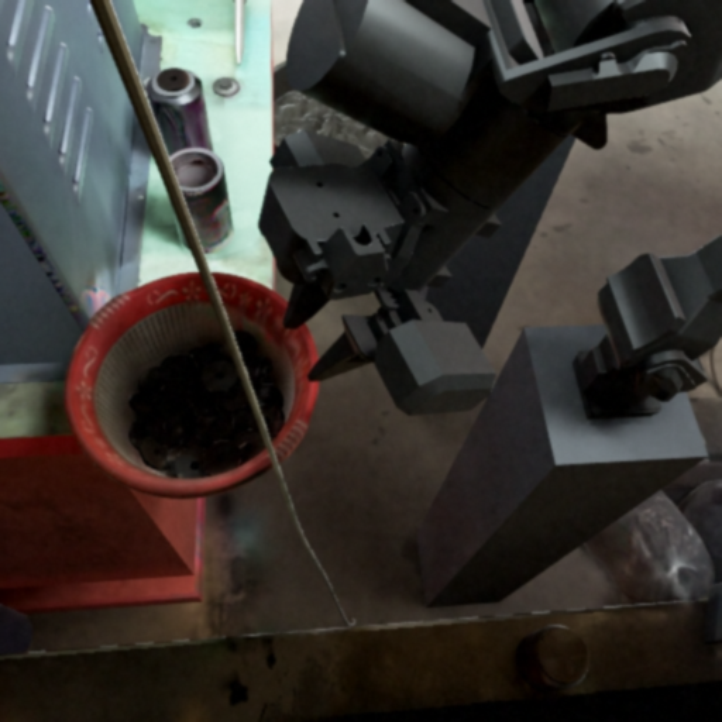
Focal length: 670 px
Seen from the camera, the point at <711, 346> lies at a depth of 49 cm.
The picture puts the point at <349, 394> at a depth of 146 cm.
The direct distance between the point at <514, 203> and the point at <547, 653> works out to 63 cm.
Of the point at <600, 271> and the point at <420, 10>, nearest the camera position is the point at <420, 10>.
